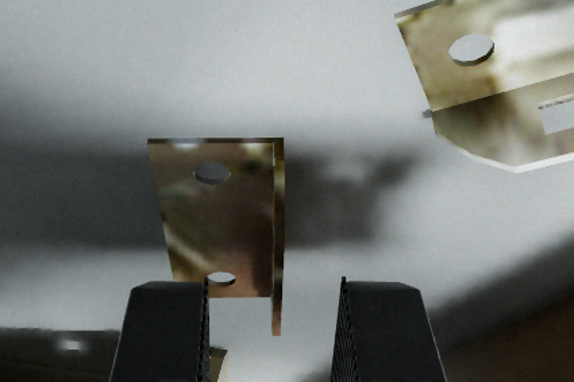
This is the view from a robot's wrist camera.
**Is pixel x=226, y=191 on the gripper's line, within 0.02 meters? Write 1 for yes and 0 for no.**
1

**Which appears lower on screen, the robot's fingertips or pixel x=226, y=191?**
the robot's fingertips

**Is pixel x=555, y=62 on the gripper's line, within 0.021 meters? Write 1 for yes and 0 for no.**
0

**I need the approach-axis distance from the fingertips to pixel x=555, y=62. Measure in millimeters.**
6 millimeters

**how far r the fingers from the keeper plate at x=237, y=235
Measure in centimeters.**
1.9 centimeters

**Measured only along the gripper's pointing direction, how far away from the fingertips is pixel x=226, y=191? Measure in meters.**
0.014 meters

